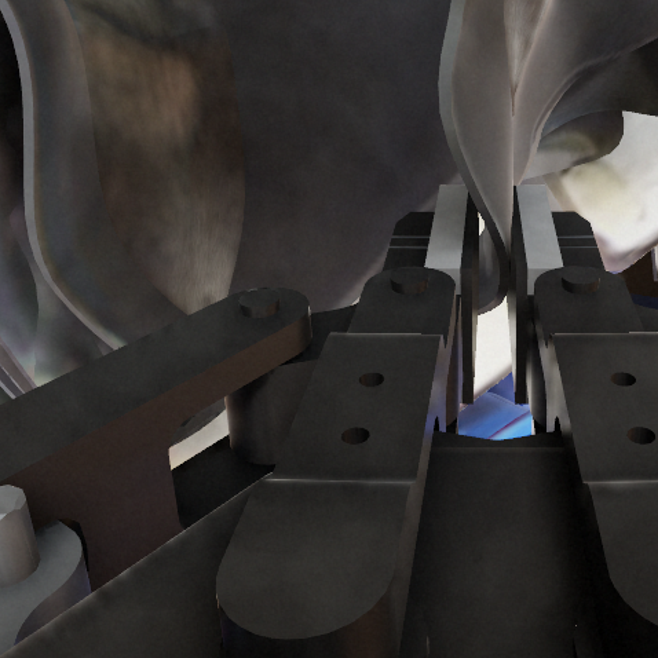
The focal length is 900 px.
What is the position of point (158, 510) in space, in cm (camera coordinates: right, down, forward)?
(-1.8, 1.9, 10.5)

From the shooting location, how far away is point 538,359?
0.382 ft

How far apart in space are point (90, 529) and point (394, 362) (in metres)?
0.04

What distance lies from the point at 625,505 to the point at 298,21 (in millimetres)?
174

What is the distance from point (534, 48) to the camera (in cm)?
15.5

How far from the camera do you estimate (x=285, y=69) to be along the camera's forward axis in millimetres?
211

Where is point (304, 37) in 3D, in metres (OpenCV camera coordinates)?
(-0.006, -0.071, 0.215)

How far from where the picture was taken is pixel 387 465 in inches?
3.06

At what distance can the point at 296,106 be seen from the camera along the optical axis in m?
0.22

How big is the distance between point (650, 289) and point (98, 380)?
48.1cm

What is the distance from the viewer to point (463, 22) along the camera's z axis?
3.80 inches

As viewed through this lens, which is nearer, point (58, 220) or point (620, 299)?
point (620, 299)

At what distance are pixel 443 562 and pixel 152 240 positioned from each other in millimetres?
117

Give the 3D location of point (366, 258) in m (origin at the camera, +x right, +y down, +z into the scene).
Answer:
(0.011, -0.021, 0.260)

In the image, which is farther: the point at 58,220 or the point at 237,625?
the point at 58,220

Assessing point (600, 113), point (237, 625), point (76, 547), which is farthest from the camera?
point (600, 113)

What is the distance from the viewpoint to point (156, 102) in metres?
0.17

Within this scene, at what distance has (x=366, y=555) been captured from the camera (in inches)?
2.58

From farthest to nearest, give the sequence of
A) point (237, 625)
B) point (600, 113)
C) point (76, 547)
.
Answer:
point (600, 113) → point (76, 547) → point (237, 625)

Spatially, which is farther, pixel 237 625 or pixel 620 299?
pixel 620 299

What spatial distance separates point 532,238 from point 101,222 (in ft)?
0.25

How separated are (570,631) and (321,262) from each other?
18.9cm

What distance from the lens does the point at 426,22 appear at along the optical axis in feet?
0.75
